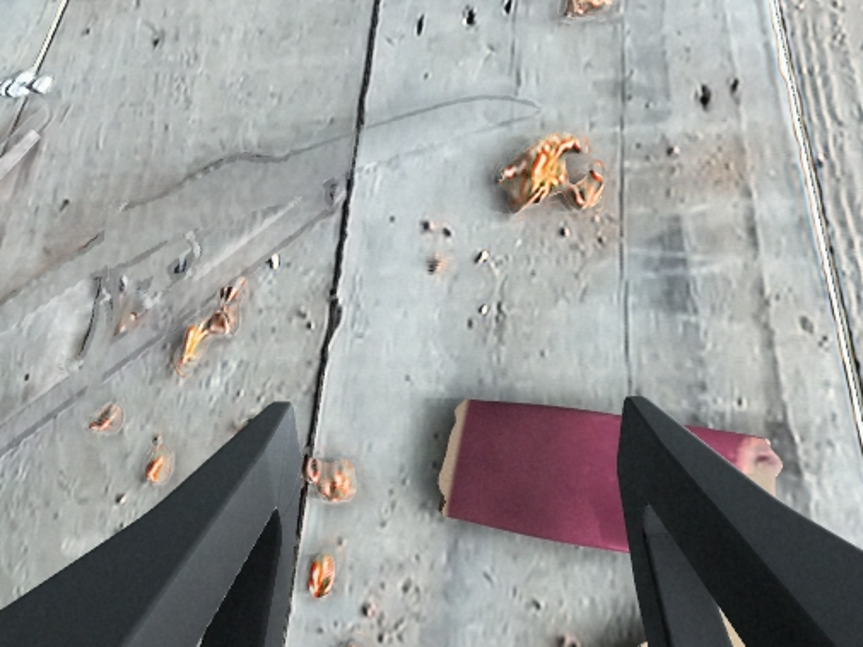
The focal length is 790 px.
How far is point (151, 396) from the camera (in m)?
0.34
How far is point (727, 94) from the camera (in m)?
0.36
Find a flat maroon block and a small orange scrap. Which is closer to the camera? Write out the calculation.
Flat maroon block: at (494, 487), depth ~ 27.7 cm
Small orange scrap: at (549, 151), depth ~ 35.2 cm
Depths: 27.7 < 35.2
Closer to the camera: flat maroon block
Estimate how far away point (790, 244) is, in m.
0.32
